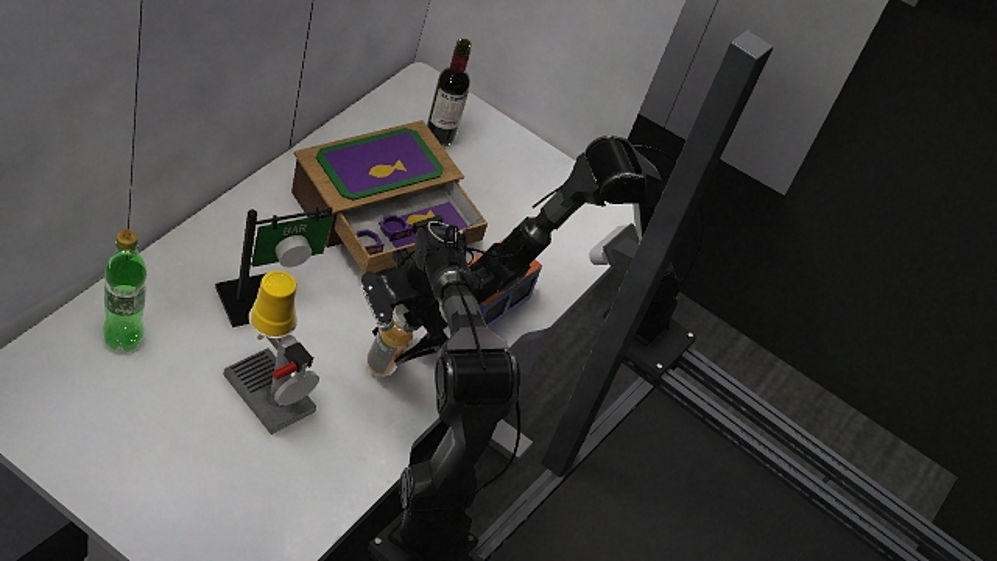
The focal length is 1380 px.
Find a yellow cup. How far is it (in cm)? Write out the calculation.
Location: (273, 323)
Edges: (273, 271), (273, 338)
Size in the image = 338 − 271 = 67 px
Actual size ≈ 10.2 cm
Depth = focal length × actual size ÷ size in the image = 1380 × 10.2 ÷ 67 = 210.1 cm
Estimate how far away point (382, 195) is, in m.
2.392
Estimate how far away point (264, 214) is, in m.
2.439
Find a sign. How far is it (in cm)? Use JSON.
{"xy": [270, 237], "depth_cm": 219.6}
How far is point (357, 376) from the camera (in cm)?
224.9
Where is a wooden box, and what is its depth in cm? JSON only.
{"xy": [309, 197], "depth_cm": 242.6}
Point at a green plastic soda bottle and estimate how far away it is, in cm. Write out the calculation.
Location: (130, 295)
Edges: (104, 296), (146, 298)
Size in the image = √((146 − 104)² + (298 − 296)²) = 42 px
Actual size ≈ 6.1 cm
Depth = focal length × actual size ÷ size in the image = 1380 × 6.1 ÷ 42 = 200.4 cm
